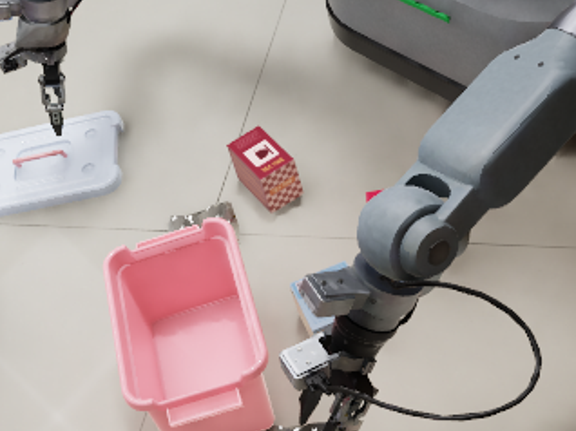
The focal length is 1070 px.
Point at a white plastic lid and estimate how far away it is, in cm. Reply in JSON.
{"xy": [78, 169], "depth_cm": 183.9}
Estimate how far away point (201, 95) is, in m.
1.90
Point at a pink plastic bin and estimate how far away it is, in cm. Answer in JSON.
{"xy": [192, 339], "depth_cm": 155.5}
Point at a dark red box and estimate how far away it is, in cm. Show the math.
Location: (268, 180)
Edge pixels: (237, 138), (294, 199)
Size in the image = √((294 − 237)² + (199 − 138)²) = 83 px
True size ≈ 13.0 cm
Depth = focal length × true size / size in the image = 1070 × 13.0 / 83 = 167.6 cm
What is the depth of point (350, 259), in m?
1.57
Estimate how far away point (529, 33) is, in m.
1.44
